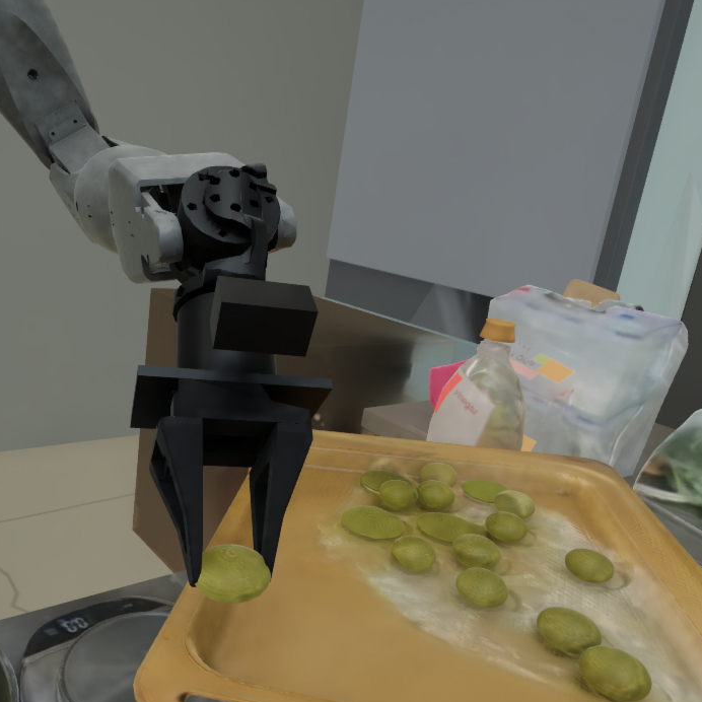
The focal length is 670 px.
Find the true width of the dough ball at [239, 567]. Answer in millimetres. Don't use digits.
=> Thirty-three millimetres.
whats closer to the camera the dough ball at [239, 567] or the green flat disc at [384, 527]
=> The dough ball.
